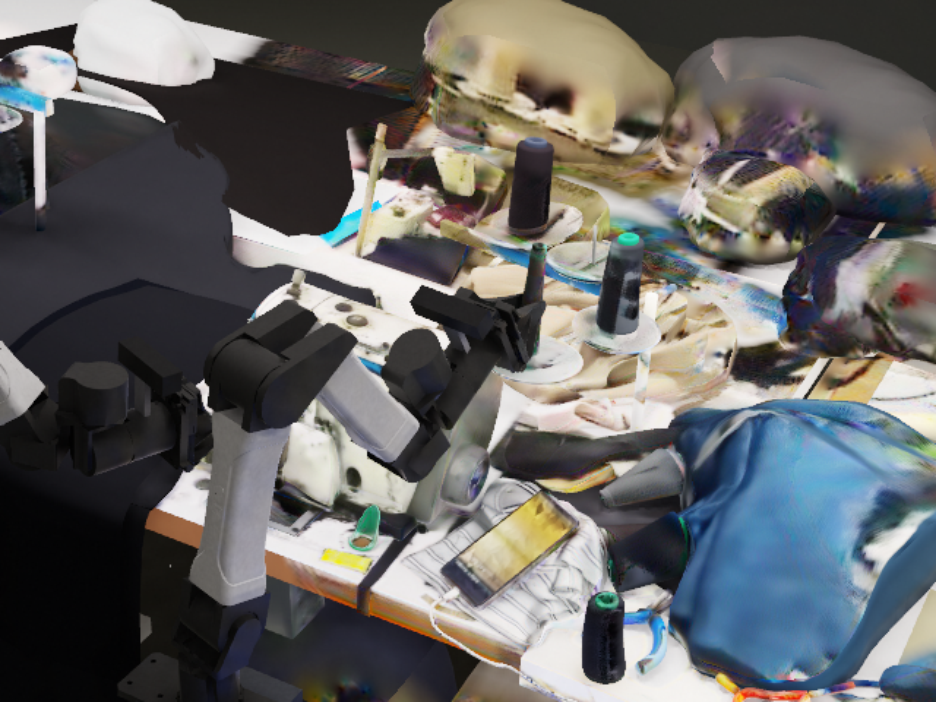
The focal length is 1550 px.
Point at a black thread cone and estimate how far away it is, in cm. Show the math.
Location: (536, 160)
Endpoints: (526, 235), (537, 137)
Size in the image = sqrt((537 - 526)^2 + (235 - 137)^2) = 99 px
True size ≈ 13.5 cm
Depth = focal length * true size / size in the image = 1550 * 13.5 / 99 = 211.4 cm
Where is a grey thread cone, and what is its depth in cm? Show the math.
Location: (661, 474)
Endpoints: (611, 483), (684, 468)
Size in the image = sqrt((684 - 611)^2 + (483 - 468)^2) = 75 px
True size ≈ 9.6 cm
Depth = focal length * true size / size in the image = 1550 * 9.6 / 75 = 198.4 cm
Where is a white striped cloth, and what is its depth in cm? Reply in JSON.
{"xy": [521, 607], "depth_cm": 177.9}
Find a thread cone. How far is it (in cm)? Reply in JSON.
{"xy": [536, 266], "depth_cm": 178.7}
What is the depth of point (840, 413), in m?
2.071
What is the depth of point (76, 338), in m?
2.147
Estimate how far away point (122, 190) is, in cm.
259.1
